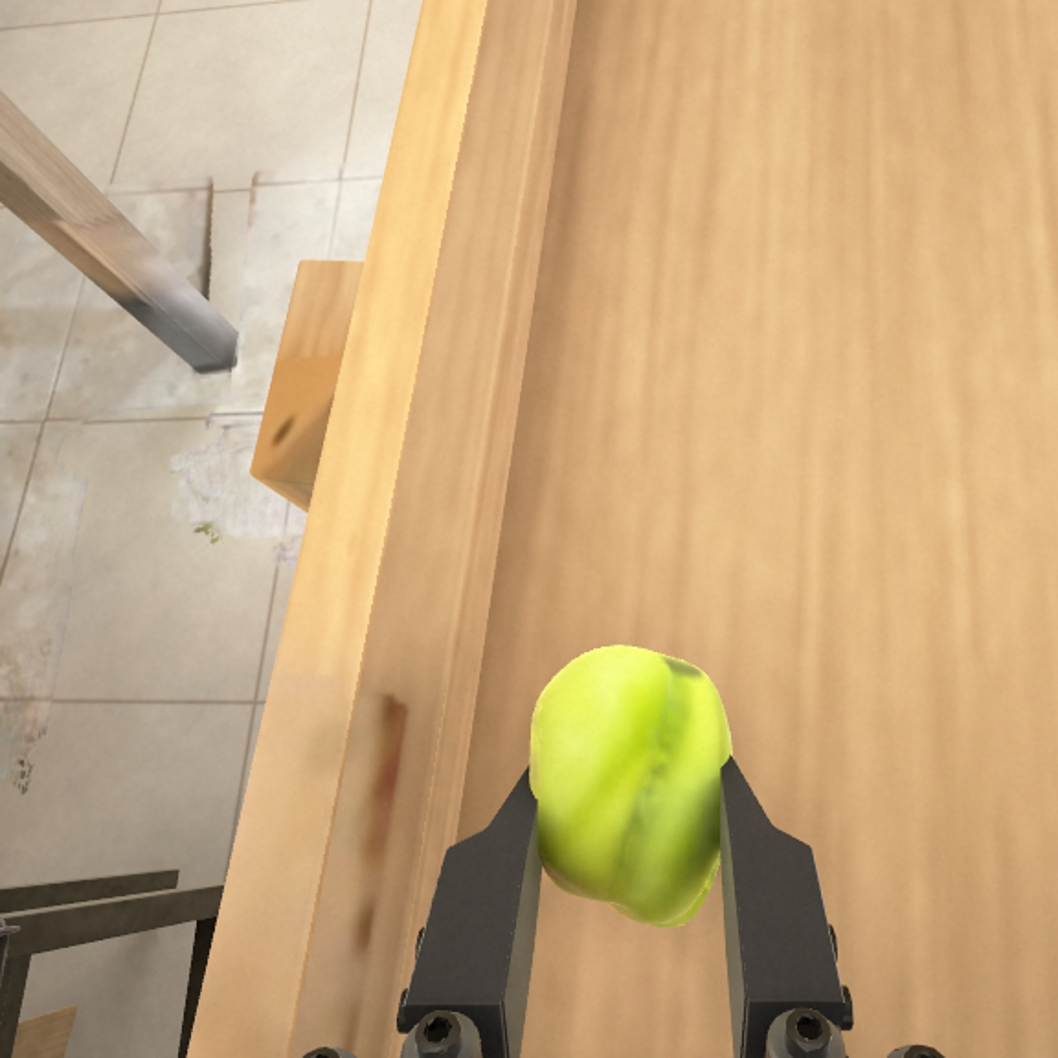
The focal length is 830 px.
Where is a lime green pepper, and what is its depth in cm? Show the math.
Position in the image: (605, 836)
Endpoints: (611, 909), (642, 648)
Size in the image = √((642 - 611)² + (909 - 648)²) = 263 px
Real size ≈ 4.5 cm
Depth = focal length · real size / size in the image = 830 · 4.5 / 263 = 14.2 cm
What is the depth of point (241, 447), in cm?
127.1
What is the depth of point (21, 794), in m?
1.137
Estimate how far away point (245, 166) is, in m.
1.453
